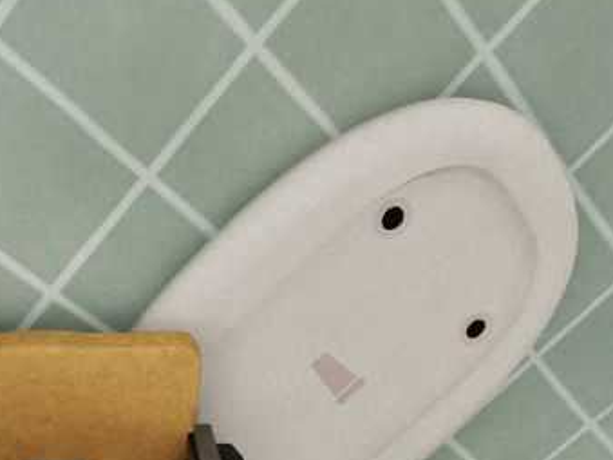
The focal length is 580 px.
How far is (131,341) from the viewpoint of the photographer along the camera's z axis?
135 millimetres

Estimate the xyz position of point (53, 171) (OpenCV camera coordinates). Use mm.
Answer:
(-61, -15, 131)

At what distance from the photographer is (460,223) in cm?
18.4

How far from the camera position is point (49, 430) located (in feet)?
0.426

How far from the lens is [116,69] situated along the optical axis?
13.3cm

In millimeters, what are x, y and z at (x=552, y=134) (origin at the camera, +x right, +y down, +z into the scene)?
(58, -23, 199)

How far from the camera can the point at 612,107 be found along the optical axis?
20.6cm

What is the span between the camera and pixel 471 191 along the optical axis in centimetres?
18.2

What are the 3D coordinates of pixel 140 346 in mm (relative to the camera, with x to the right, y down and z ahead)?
(-40, 28, 133)

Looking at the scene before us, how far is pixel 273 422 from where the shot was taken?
176 mm

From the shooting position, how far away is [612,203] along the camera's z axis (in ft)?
0.718

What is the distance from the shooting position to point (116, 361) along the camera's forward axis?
130 millimetres

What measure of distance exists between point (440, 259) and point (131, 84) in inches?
3.89
